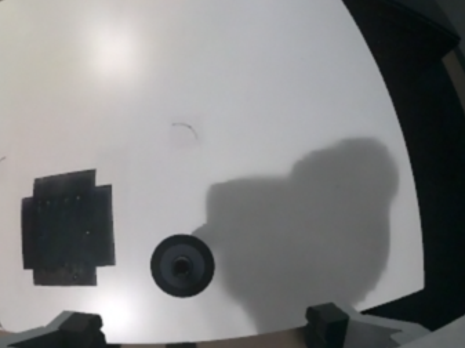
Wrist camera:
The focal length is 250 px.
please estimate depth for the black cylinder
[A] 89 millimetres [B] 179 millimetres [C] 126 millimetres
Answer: [C]
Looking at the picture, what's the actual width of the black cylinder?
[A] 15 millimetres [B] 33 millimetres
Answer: [B]
